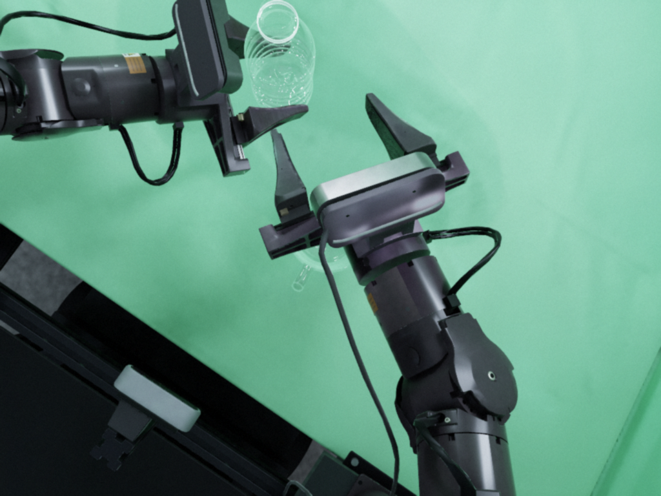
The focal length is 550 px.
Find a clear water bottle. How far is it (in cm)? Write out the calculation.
Position in the image: (287, 81)
Opposite edges: (244, 53), (315, 53)
Span in pixels = 315 − 244 = 71 px
Actual span ≈ 5.8 cm
Depth = focal length × actual span / span in pixels = 550 × 5.8 / 71 = 44.9 cm
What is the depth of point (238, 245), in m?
0.654
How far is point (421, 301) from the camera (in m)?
0.361
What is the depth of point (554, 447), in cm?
67.1
